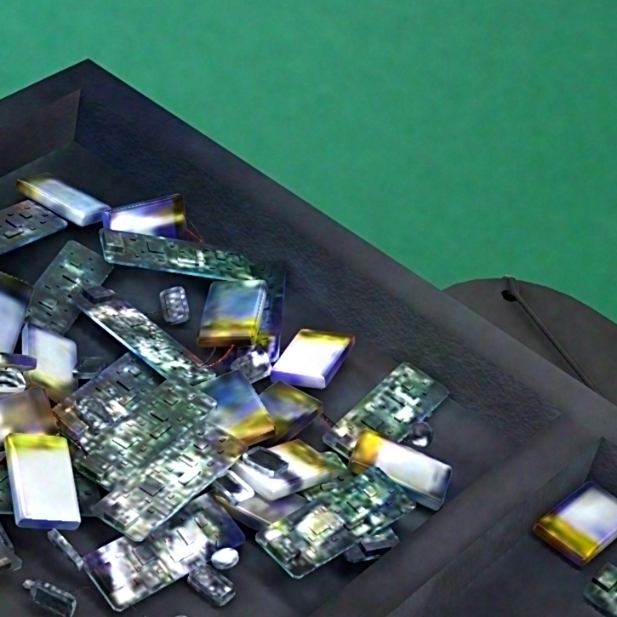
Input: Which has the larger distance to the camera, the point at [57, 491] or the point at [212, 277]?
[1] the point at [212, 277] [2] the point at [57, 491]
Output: 1
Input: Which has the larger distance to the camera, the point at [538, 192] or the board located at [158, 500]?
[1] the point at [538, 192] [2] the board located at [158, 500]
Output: 1
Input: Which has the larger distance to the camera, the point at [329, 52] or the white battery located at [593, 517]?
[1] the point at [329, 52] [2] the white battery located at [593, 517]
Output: 1
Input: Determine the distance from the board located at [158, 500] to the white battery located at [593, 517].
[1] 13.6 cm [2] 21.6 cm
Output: 1
